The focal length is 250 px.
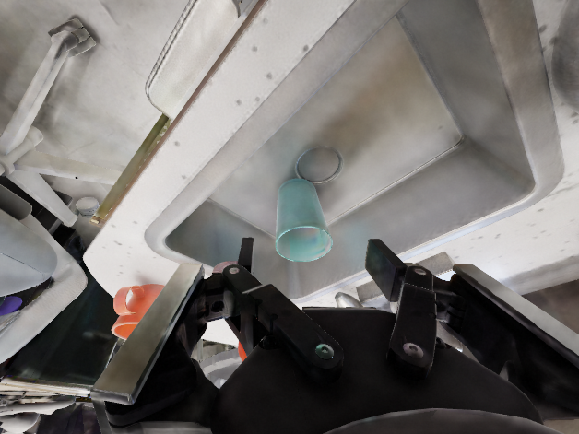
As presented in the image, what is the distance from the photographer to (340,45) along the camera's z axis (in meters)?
0.10

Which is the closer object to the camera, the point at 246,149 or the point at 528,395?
the point at 528,395

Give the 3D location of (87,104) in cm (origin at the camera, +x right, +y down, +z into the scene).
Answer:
(-54.2, -30.0, 63.2)

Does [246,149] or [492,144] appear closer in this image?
[246,149]

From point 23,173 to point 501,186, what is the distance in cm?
91.8

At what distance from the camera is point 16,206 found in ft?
1.37

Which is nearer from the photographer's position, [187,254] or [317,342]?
[317,342]

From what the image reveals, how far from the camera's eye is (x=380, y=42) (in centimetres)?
16.2

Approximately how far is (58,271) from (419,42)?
2.307 ft

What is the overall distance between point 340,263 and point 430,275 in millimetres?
144

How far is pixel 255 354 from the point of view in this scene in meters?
0.07

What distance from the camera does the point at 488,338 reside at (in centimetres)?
10.0

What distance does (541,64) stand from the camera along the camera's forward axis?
11.6 centimetres

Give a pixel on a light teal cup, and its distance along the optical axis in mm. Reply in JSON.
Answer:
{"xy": [292, 240], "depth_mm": 236}

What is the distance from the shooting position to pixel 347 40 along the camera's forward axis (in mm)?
102

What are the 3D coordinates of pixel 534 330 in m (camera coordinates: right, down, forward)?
(0.080, 0.037, 0.086)

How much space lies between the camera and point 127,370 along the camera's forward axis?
5.9 centimetres

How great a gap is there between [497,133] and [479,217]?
0.202ft
